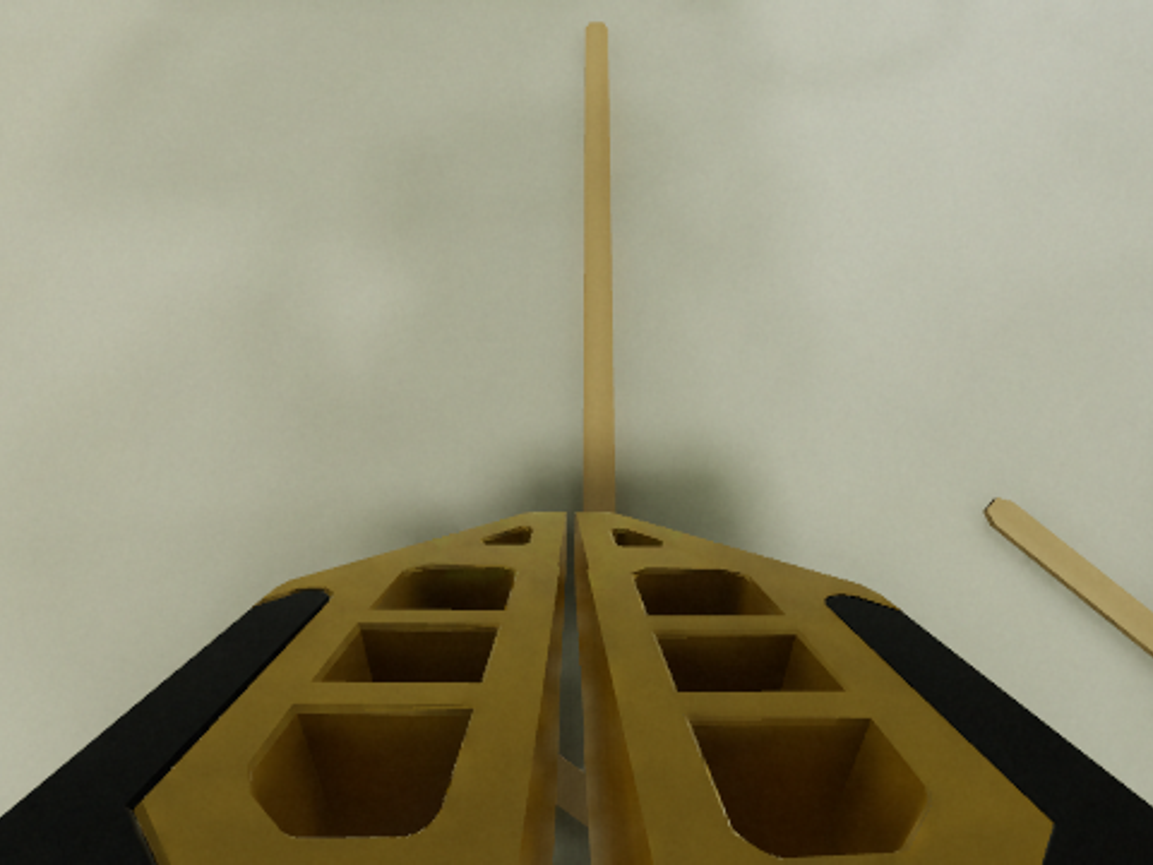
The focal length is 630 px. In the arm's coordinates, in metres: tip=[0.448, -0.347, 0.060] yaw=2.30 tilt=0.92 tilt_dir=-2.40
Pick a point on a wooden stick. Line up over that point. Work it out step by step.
Wooden stick: pixel (594, 275)
Going straight down, the gripper lands at: (568, 570)
Offset right in the picture: about 0.005 m
Offset up in the picture: about 0.057 m
Picture right, in the arm's axes = (cos(yaw), sin(yaw)) = (cos(2.30), sin(2.30)) = (-0.666, 0.746)
Picture up, in the arm's axes = (-sin(yaw), cos(yaw)) = (-0.746, -0.666)
Move = offset right * picture right + offset up * picture up = 0.005 * (-0.666, 0.746) + 0.057 * (-0.746, -0.666) = (-0.046, -0.034) m
New position = tip + move = (0.448, -0.347) + (-0.046, -0.034) = (0.402, -0.381) m
Length of the move = sqrt((-0.046)^2 + (-0.034)^2) = 0.057 m
Already lined up (within 0.02 m)? 0.057 >= 0.02, so no
